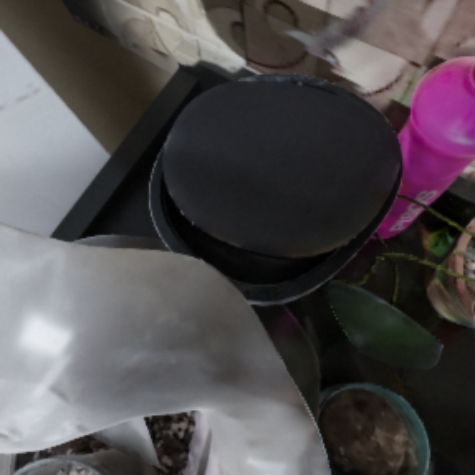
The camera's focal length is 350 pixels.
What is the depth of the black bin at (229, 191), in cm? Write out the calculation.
True span ≈ 16.8 cm
Opposite edges: (178, 115), (367, 241)
Apparent span = √((367 - 178)² + (241 - 115)²) = 227 px
Distance from the camera = focal length · true span / apparent span = 350 · 16.8 / 227 = 25.9 cm
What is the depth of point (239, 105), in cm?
27.2
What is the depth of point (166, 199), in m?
0.279
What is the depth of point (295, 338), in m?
0.312
